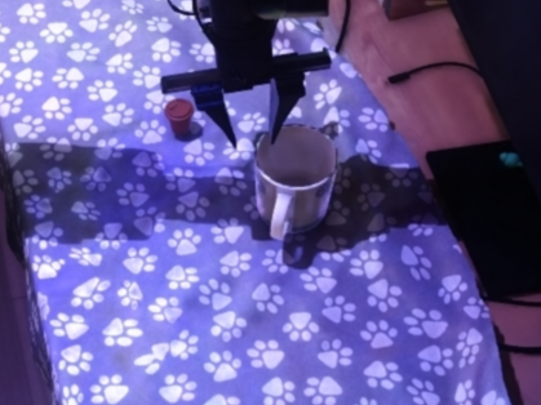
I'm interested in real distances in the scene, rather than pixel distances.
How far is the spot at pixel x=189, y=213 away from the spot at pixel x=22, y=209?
Close to 0.18 m.
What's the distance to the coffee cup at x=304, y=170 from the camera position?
About 1.44 m from the camera.
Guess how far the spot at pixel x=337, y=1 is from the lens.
Roughly 1.64 m from the viewpoint.
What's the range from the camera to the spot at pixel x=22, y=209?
About 1.42 m.
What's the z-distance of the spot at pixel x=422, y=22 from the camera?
That's 1.62 m.
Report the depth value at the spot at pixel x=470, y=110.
The spot at pixel x=470, y=110 sits about 1.54 m away.
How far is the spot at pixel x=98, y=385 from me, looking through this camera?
1.29 m, roughly.
